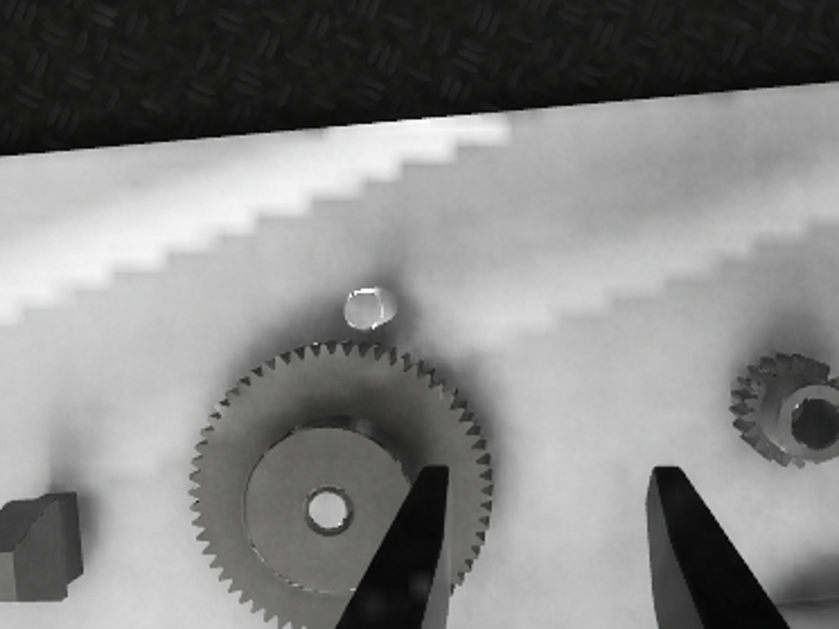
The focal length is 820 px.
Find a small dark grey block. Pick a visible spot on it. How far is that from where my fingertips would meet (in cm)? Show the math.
Where the fingertips would meet: at (550, 484), depth ≈ 12.7 cm
Small dark grey block: at (19, 555), depth ≈ 15.6 cm
Forward = object depth - fingertip depth = 15.6 - 12.7 = 2.9 cm
Right of the fingertips ≈ -10.0 cm
Down from the fingertips ≈ 1.9 cm
Straight-line distance = sqrt(forward^2 + right^2 + down^2) = sqrt(2.9^2 + (-10.0)^2 + 1.9^2) = 10.6 cm
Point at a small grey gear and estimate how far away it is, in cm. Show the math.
Location: (765, 386)
Opposite edges: (769, 460), (818, 362)
Apparent span = sqrt((818 - 769)^2 + (460 - 362)^2) = 110 px
True span ≈ 2.3 cm
Depth = focal length * true span / apparent span = 820 * 2.3 / 110 = 17.1 cm
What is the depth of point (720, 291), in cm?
17.4
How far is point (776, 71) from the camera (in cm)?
17.7
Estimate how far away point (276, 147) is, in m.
0.17
